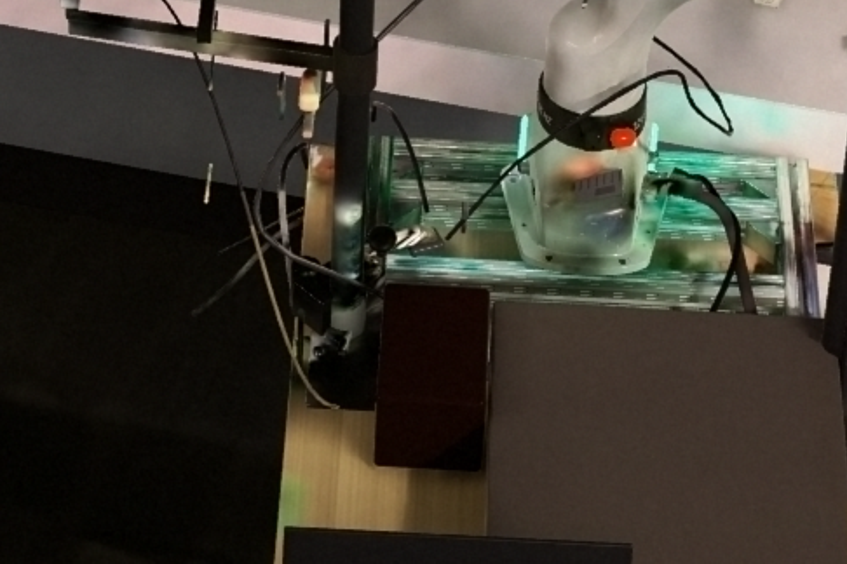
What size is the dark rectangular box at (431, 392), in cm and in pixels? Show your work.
Actual size ≈ 19.6 cm
Edges: (427, 468), (437, 285)
Size in pixels = √((437 − 427)² + (468 − 285)²) = 183 px
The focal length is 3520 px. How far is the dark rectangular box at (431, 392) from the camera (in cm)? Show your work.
Depth = focal length × actual size / size in pixels = 3520 × 19.6 / 183 = 377.0 cm
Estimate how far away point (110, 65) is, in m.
5.20
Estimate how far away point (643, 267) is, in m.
3.79
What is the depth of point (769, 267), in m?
3.89
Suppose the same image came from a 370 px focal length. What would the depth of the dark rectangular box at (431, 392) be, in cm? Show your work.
Depth = focal length × actual size / size in pixels = 370 × 19.6 / 183 = 39.6 cm
